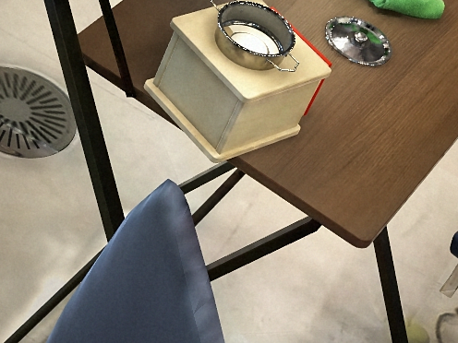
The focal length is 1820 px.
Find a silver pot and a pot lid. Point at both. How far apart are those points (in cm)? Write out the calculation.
Silver pot: at (262, 28), depth ≈ 223.5 cm
Pot lid: at (351, 29), depth ≈ 249.0 cm
Difference in the image plane ≈ 12.2 cm
Depth difference = 249.0 − 223.5 = 25.5 cm
Total distance = √(difference in the image plane² + depth difference²) = √(12.2² + 25.5²) = 28.3 cm
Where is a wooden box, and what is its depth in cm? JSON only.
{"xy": [198, 100], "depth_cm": 220.1}
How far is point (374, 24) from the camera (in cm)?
252.6
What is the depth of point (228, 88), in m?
2.157
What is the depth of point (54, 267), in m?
2.961
